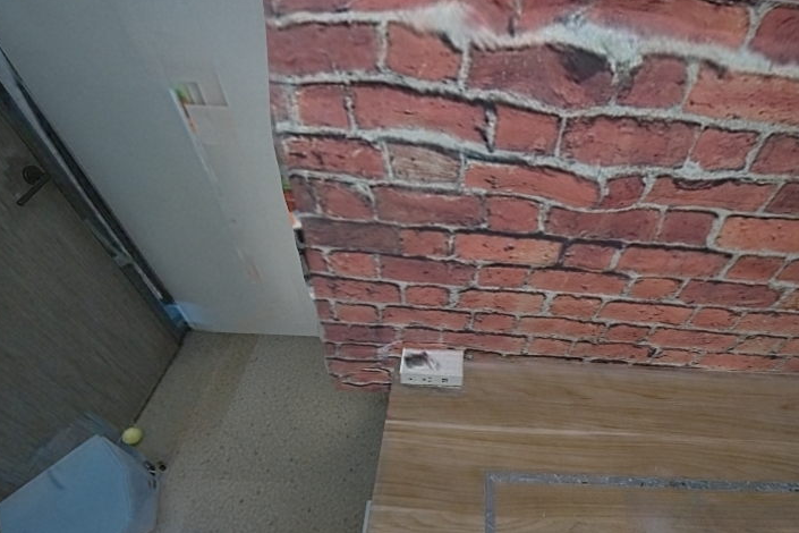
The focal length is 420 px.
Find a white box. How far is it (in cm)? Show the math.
Location: (449, 363)
Endpoints: (400, 365), (463, 368)
Apparent size = √((463 − 400)² + (368 − 365)²) = 63 px
Physical size ≈ 13.9 cm
Depth = focal length × physical size / apparent size = 420 × 13.9 / 63 = 92.7 cm
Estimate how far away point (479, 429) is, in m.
0.881
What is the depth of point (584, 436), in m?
0.879
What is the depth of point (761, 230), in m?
0.713
